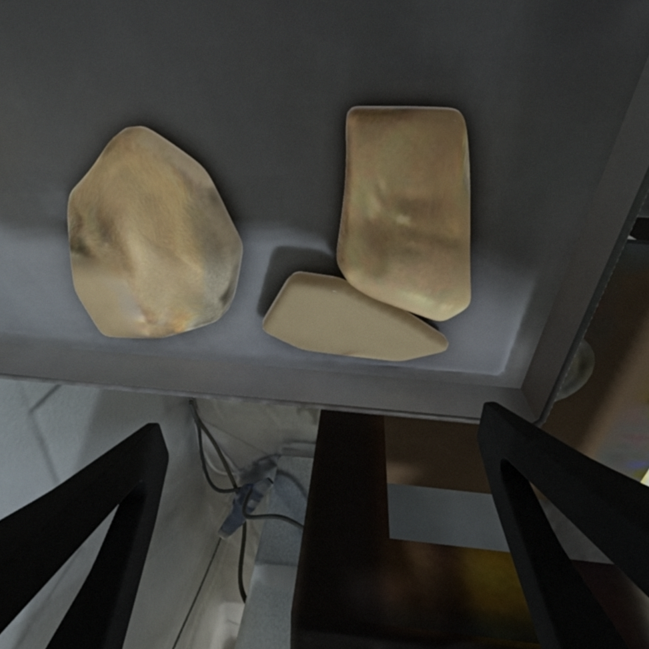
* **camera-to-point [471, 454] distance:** 739 mm
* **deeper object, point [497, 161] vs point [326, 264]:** point [326, 264]
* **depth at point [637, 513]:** 62 mm
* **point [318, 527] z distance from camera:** 191 mm
